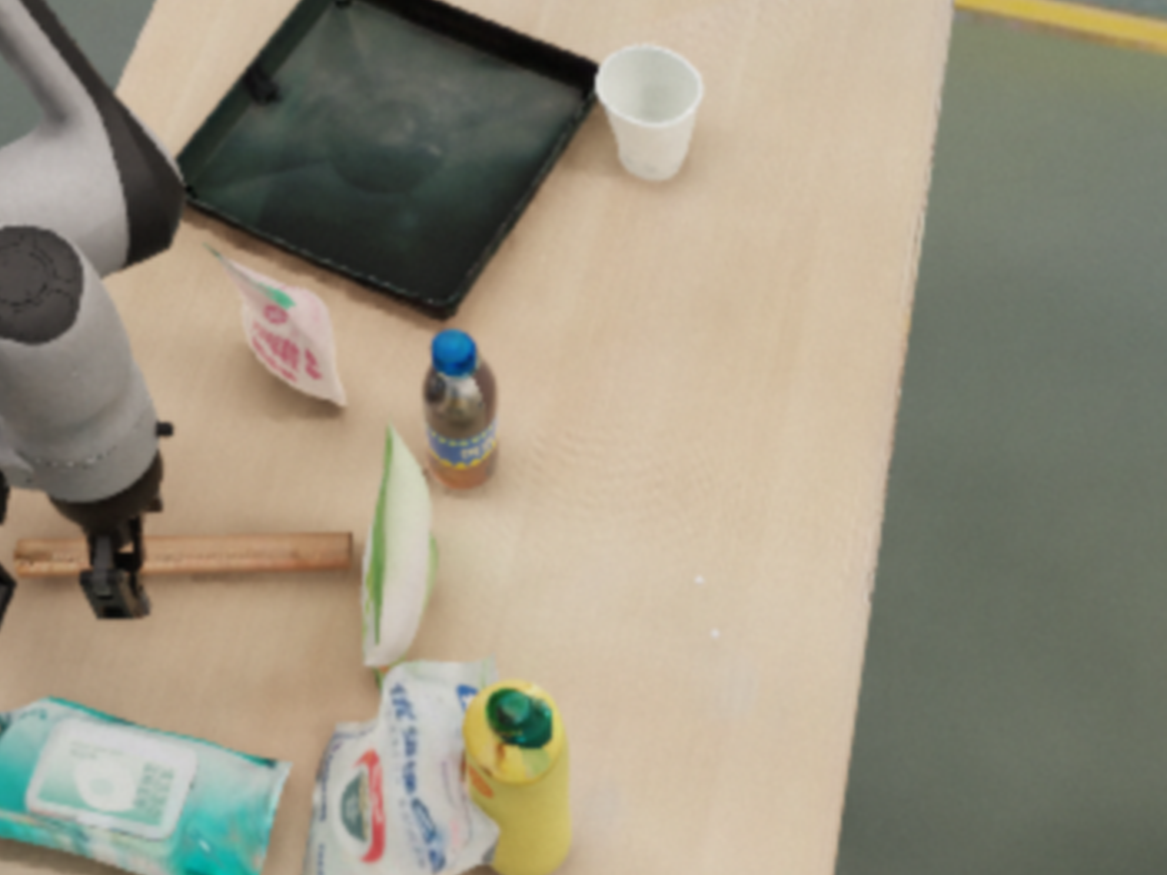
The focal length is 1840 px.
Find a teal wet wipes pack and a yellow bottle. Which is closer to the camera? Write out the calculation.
Teal wet wipes pack: at (44, 766), depth ≈ 120.7 cm
Yellow bottle: at (500, 776), depth ≈ 106.9 cm
Comparison: 106.9 < 120.7
Closer: yellow bottle
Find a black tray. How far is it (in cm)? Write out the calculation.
Location: (427, 151)
Opposite edges: (242, 69), (533, 199)
Apparent size = sqrt((533 - 242)^2 + (199 - 69)^2) = 319 px
Physical size ≈ 27.6 cm
Depth = focal length * physical size / apparent size = 1840 * 27.6 / 319 = 159.2 cm
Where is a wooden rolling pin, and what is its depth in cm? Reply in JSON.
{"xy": [310, 560], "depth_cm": 132.6}
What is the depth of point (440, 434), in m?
1.31
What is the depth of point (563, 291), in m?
1.48
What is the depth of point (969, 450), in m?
2.24
